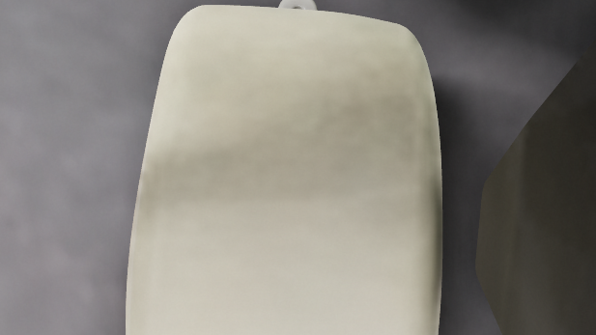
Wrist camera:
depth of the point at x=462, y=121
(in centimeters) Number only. 13.8
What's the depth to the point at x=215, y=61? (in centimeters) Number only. 10.1
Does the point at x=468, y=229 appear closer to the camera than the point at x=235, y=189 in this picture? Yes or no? No
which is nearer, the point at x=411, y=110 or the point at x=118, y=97 point at x=411, y=110
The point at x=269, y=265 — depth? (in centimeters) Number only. 9.1
